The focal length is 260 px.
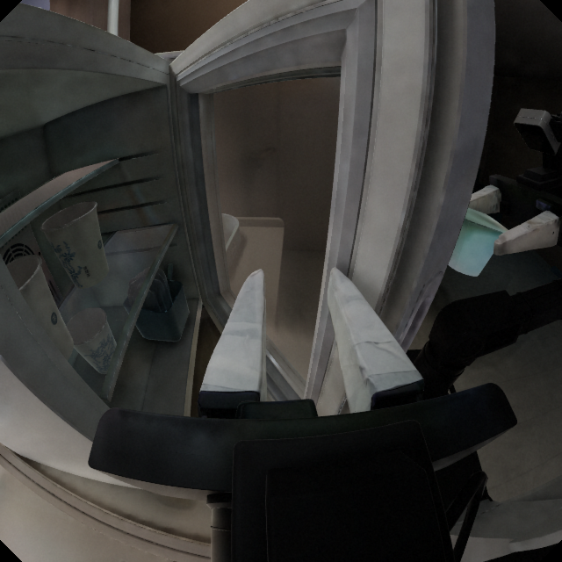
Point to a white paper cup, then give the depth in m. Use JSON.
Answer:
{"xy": [85, 266], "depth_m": 0.240}

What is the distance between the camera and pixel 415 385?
2.60 inches

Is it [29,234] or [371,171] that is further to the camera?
[29,234]

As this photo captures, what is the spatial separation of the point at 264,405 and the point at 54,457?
0.974ft

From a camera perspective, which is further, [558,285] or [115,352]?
[558,285]

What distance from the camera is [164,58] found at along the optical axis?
236 mm

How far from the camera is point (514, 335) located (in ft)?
0.872

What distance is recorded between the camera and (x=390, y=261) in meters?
0.096

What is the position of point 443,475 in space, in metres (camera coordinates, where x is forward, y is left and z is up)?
(0.258, -0.237, -0.284)

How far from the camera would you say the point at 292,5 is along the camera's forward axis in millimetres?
77

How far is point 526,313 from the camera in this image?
256 millimetres

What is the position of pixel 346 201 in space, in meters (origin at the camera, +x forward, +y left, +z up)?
(0.109, -0.029, 0.035)

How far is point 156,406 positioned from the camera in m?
0.304

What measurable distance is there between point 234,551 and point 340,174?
126 mm

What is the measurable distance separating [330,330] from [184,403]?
26.2cm

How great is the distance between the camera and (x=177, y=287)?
418 mm

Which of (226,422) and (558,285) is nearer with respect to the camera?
(226,422)

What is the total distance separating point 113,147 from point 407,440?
16.79 inches

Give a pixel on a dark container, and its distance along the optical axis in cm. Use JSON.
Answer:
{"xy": [161, 331], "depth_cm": 37.2}
